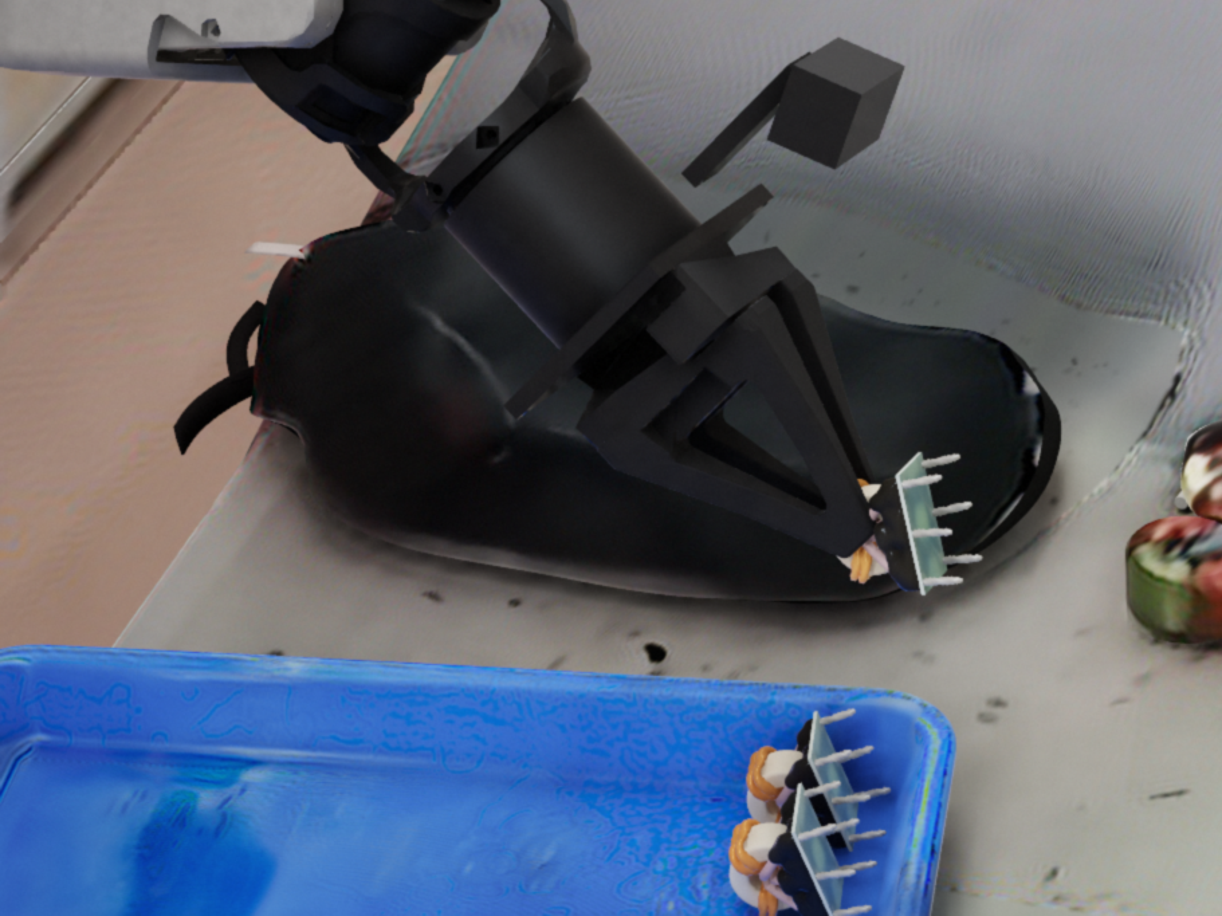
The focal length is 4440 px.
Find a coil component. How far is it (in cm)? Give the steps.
Pixel: (906, 538)
Opposite edges: (891, 478), (920, 592)
Apparent size = √((920 - 891)² + (592 - 478)²) = 118 px
Real size ≈ 3.5 cm
Distance = focal length · real size / apparent size = 4440 · 3.5 / 118 = 131.7 cm
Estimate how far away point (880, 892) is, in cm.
135.4
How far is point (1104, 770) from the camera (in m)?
1.415
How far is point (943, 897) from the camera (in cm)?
136.2
